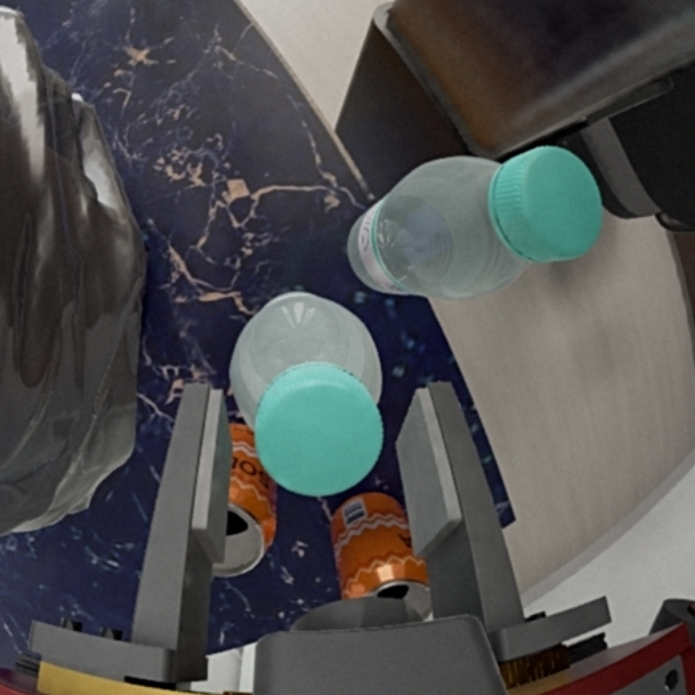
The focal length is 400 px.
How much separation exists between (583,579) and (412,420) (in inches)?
69.48

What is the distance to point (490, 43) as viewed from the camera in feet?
0.596

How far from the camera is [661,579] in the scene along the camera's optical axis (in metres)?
1.036

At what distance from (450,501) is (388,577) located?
183 millimetres

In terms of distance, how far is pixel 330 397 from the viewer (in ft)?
0.311

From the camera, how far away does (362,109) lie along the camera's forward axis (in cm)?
38.4

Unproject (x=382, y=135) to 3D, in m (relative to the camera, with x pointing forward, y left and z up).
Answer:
(0.384, -0.043, 0.221)

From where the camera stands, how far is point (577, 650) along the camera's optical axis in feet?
0.234

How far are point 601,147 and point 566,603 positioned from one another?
5.039 ft

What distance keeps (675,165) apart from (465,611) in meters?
0.697

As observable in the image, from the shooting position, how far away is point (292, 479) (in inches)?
3.82

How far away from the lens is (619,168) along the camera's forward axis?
628 millimetres

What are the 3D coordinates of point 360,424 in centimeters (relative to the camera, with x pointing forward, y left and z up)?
(9.7, -0.3, -1.9)

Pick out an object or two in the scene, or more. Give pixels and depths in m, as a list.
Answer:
- clear water bottle (450, 199): 0.131 m

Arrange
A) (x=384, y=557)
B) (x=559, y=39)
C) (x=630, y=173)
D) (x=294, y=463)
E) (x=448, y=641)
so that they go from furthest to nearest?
(x=630, y=173), (x=384, y=557), (x=559, y=39), (x=294, y=463), (x=448, y=641)

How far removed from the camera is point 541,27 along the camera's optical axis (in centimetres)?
14.3

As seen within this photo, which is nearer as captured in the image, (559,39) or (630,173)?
(559,39)

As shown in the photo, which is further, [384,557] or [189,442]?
[384,557]
